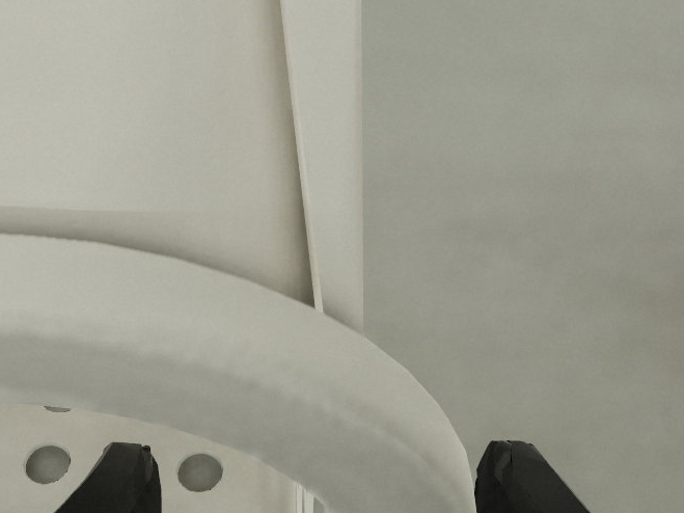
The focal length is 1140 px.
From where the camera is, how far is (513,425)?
23.9 cm

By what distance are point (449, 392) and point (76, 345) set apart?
20.4cm

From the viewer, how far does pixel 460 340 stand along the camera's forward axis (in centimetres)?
25.0

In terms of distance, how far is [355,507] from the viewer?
52mm

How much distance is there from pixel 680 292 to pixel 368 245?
0.071 m

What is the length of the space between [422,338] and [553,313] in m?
0.030

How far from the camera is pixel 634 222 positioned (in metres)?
0.270

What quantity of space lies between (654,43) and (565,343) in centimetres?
9.8

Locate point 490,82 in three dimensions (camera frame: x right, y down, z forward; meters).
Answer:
(0.038, -0.044, 0.294)

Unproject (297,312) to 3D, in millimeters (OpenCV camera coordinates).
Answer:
(-2, 2, 47)

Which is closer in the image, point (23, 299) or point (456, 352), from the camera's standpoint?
point (23, 299)

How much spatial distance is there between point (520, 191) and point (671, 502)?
82mm

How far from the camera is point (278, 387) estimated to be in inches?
1.77

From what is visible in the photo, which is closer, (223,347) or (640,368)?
(223,347)

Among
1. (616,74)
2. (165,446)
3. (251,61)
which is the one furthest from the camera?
(616,74)

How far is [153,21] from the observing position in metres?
0.063

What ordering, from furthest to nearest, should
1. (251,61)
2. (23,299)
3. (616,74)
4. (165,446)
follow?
1. (616,74)
2. (165,446)
3. (251,61)
4. (23,299)

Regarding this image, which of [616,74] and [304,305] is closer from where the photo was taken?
[304,305]

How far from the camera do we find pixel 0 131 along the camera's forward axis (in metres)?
0.056

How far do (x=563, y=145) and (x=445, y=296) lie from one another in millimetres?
55

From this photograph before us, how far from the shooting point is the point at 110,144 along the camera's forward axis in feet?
0.183

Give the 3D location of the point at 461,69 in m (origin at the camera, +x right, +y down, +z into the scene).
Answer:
(0.031, -0.048, 0.296)

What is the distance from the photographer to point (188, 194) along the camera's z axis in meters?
0.055
